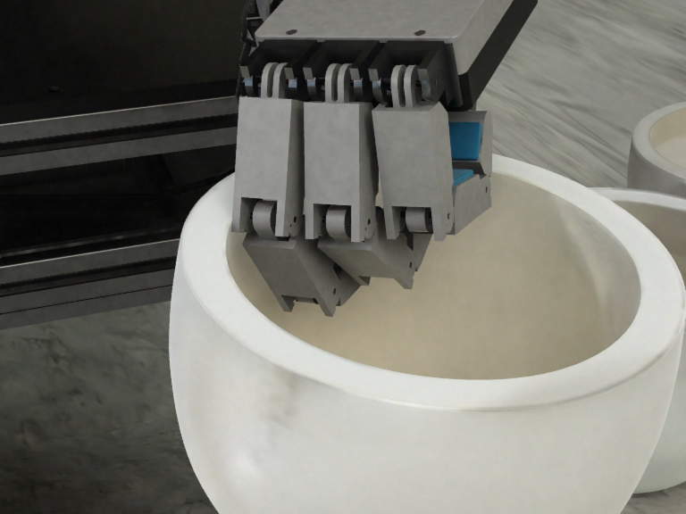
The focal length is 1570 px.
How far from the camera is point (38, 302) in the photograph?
88.8cm

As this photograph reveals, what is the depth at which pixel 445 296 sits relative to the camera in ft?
2.65

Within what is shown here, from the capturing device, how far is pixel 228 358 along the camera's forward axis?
2.071 feet

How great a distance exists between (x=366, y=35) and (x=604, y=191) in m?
0.57

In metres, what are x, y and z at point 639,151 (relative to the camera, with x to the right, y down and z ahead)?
(0.255, -0.091, 1.352)

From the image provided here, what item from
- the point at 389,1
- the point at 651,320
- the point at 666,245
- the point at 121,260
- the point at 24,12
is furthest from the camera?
the point at 666,245

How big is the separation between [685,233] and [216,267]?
0.64 meters

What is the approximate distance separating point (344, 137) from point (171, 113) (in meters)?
0.21

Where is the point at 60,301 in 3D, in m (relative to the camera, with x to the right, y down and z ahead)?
(-0.161, 0.025, 0.894)

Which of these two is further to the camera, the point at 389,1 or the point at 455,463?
the point at 389,1

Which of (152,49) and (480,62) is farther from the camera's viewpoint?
(152,49)

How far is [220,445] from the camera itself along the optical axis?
2.145 feet

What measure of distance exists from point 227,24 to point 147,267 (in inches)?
6.33

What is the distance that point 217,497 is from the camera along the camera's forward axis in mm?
682

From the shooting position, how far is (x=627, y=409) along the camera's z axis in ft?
2.08

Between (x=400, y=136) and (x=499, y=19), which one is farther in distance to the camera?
(x=499, y=19)

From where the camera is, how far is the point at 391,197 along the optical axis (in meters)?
0.69

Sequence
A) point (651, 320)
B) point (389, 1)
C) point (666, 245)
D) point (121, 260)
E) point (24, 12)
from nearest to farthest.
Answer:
point (651, 320), point (389, 1), point (121, 260), point (24, 12), point (666, 245)

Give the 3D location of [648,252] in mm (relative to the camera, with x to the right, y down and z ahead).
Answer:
(139, -2, 714)

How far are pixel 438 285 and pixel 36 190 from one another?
1.117ft

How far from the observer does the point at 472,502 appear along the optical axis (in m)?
0.62

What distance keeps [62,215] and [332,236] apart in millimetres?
346

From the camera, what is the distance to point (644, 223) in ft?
4.03
